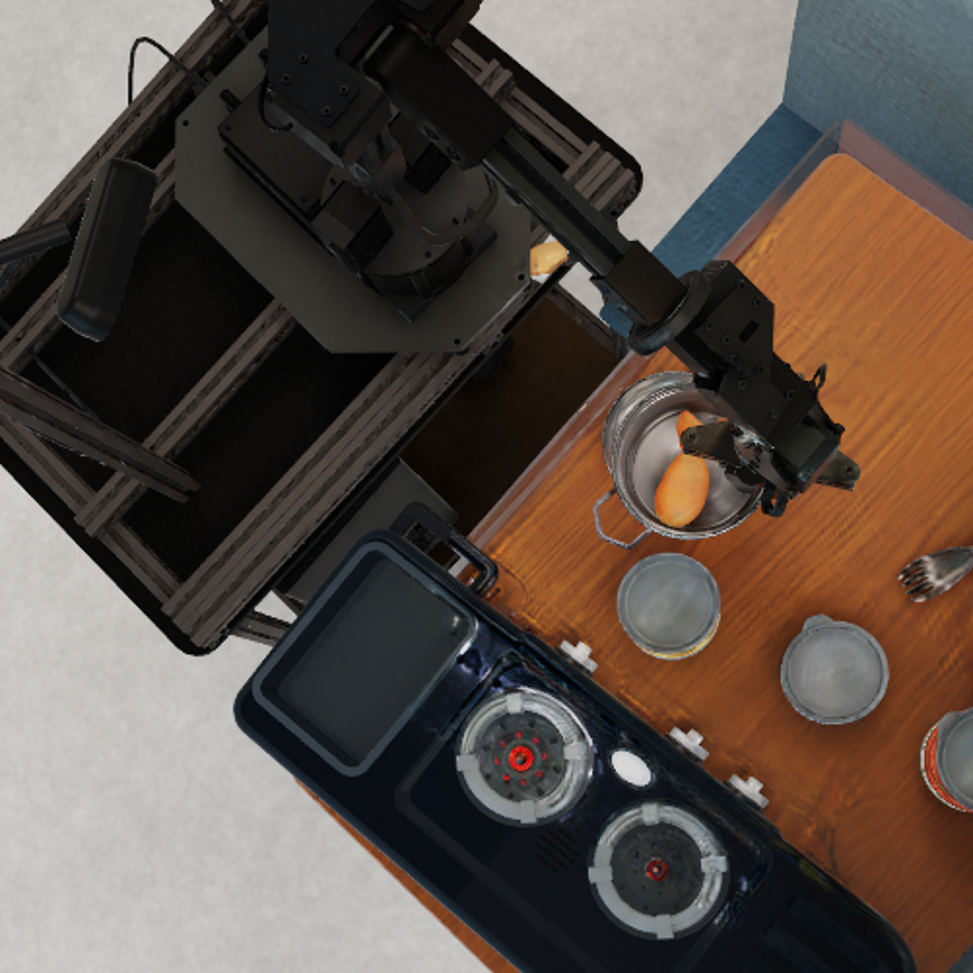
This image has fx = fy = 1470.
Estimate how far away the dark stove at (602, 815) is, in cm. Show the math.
Physical span ~ 18.1 cm
Edge pixels: (490, 945), (671, 736)
Apparent span = sqrt((671 - 490)**2 + (945 - 736)**2) = 276 px
Distance from the camera = focal length * physical span / apparent span = 1470 * 18.1 / 276 = 96.4 cm
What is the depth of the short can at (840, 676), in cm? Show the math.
Physical span ~ 6.6 cm
Edge pixels: (786, 649), (882, 697)
Apparent span = sqrt((882 - 786)**2 + (697 - 649)**2) = 107 px
Distance from the camera = focal length * physical span / apparent span = 1470 * 6.6 / 107 = 90.7 cm
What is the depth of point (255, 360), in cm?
109.8
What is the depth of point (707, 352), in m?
0.725
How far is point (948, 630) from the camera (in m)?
0.967
